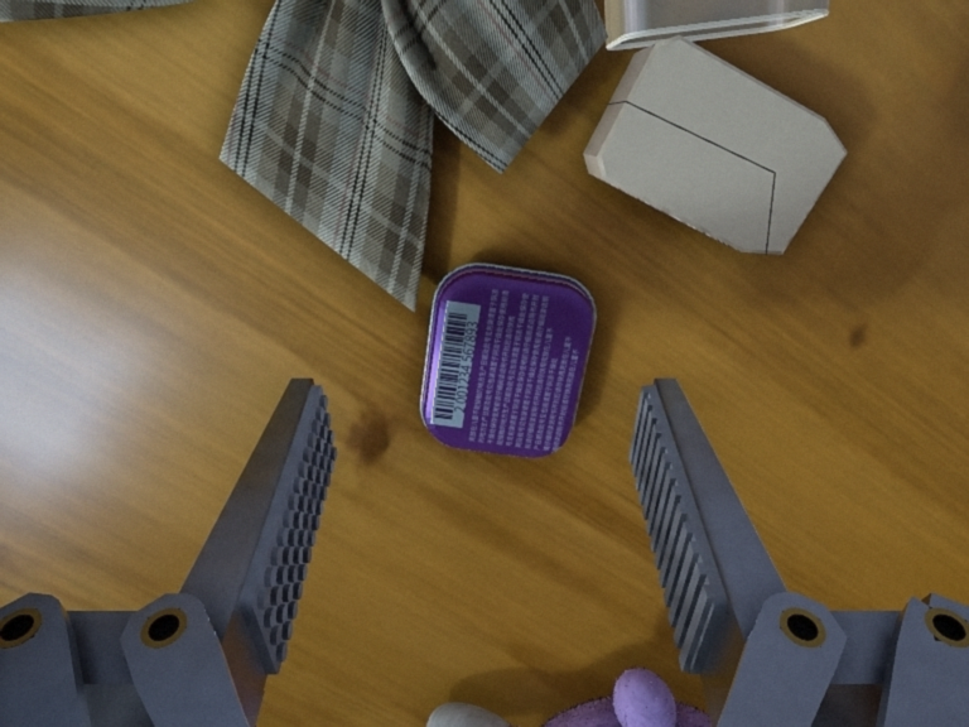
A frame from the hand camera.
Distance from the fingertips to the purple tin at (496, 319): 37 millimetres.
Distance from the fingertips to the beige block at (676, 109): 84 millimetres.
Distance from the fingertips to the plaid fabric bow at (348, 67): 91 millimetres.
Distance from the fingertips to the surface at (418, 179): 65 millimetres.
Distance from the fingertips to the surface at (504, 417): 41 millimetres.
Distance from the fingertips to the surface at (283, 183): 82 millimetres.
